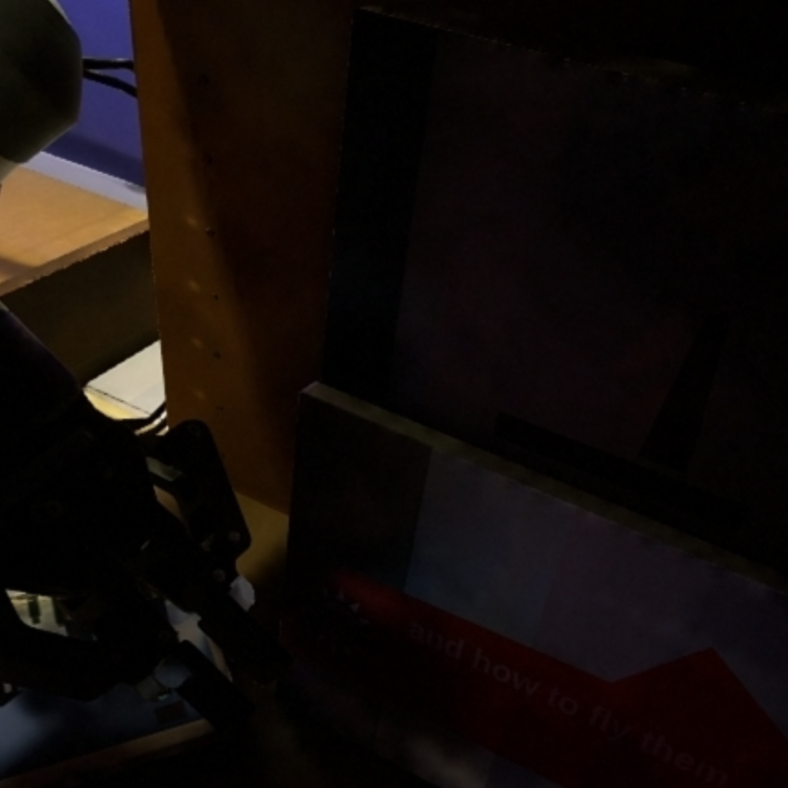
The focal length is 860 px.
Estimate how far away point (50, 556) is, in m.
0.290
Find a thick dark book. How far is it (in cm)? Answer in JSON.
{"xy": [660, 211], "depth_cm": 21.7}
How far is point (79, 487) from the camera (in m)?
0.308
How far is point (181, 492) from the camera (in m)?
0.354
